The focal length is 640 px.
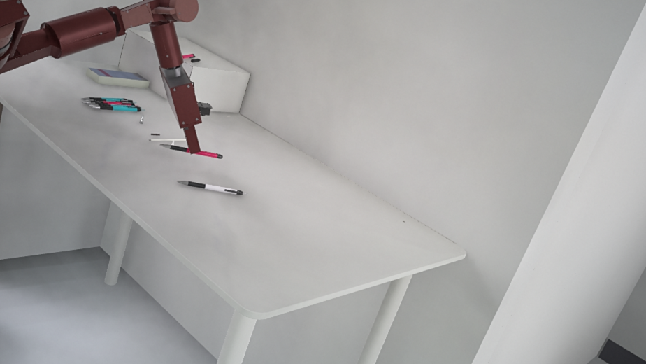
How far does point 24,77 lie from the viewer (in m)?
1.54

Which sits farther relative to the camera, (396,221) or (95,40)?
(396,221)

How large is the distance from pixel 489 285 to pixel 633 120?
0.54 metres

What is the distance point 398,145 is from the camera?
155.0cm

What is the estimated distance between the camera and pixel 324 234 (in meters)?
1.26

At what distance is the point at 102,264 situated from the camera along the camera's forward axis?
7.485 ft

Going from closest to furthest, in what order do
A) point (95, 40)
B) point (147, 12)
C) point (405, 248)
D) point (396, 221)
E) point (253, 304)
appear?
point (253, 304) → point (95, 40) → point (147, 12) → point (405, 248) → point (396, 221)

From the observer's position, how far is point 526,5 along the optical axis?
1339mm

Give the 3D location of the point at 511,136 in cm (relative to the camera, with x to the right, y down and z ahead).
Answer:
(40.4, -9.8, 137.2)

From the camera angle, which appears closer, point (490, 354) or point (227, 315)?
point (490, 354)

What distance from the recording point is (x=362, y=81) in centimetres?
161.0

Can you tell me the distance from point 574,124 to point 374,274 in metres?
0.52

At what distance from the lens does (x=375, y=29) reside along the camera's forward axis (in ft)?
5.18

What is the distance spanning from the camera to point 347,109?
1.64m

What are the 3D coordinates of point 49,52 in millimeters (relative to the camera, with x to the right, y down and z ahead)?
(-439, -207, 1020)

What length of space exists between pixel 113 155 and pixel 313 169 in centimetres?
53.2

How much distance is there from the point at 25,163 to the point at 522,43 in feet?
5.04
